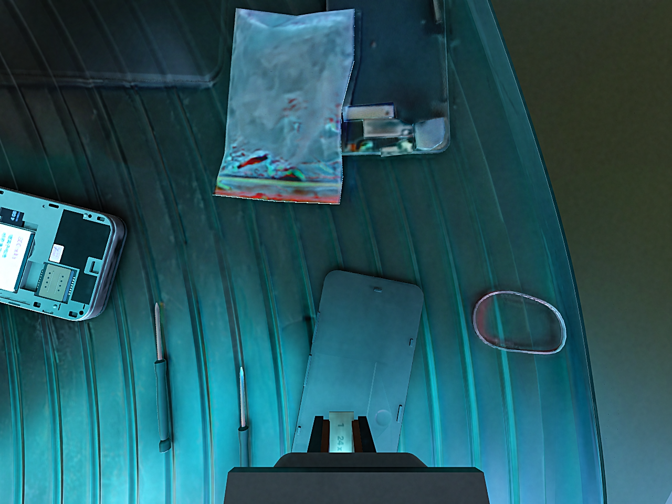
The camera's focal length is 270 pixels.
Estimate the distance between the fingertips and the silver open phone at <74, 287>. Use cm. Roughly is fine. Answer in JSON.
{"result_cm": 16}
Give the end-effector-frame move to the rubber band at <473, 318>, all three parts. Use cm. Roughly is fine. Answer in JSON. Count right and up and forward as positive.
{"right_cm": 7, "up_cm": 5, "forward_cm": 3}
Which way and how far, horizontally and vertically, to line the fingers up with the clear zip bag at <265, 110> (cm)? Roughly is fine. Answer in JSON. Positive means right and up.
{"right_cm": -4, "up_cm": 16}
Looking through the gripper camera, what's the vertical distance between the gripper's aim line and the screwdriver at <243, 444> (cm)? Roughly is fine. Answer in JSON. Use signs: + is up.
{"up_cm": -2}
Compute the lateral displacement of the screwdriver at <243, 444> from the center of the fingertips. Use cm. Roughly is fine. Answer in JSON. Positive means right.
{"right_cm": -5}
